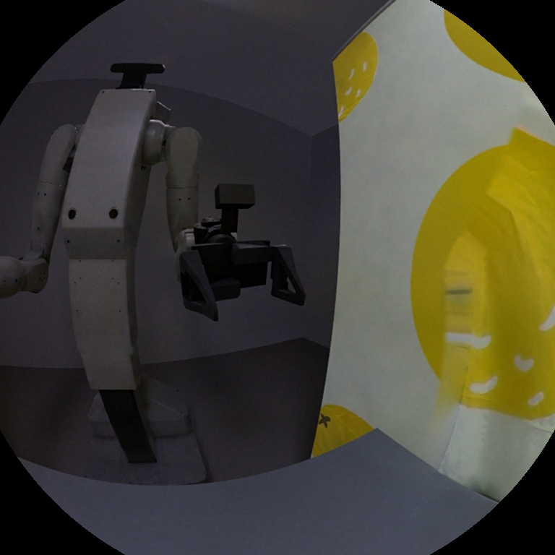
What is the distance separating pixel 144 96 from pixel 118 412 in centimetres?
95.6

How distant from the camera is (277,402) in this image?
1.426 metres

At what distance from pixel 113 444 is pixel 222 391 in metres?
1.030

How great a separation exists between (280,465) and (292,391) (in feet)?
2.507

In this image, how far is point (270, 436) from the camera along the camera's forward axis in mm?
1060

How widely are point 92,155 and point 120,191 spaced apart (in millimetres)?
143

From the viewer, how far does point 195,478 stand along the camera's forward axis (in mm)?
506

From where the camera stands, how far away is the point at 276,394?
1542mm

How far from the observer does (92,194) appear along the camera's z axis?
363 millimetres

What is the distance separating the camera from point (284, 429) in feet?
3.714

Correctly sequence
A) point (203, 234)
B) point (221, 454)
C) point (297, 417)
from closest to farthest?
point (203, 234)
point (221, 454)
point (297, 417)

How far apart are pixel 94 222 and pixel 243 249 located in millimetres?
426

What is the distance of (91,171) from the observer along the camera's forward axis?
35.1cm

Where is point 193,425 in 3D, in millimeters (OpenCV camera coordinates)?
(-527, 925, 1076)

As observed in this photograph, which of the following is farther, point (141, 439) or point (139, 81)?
point (141, 439)

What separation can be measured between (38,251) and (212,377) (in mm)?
1646

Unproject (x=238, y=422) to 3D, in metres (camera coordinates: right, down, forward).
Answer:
(-0.248, 0.931, 1.173)

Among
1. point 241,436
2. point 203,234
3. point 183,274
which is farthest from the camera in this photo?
point 241,436

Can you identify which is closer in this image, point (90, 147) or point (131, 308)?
point (90, 147)

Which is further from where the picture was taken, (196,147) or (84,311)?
(196,147)

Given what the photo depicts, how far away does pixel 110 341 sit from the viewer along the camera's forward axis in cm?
46.1

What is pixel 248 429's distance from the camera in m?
1.113

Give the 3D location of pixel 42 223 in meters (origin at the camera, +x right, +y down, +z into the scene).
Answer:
(-0.711, -0.163, 0.366)
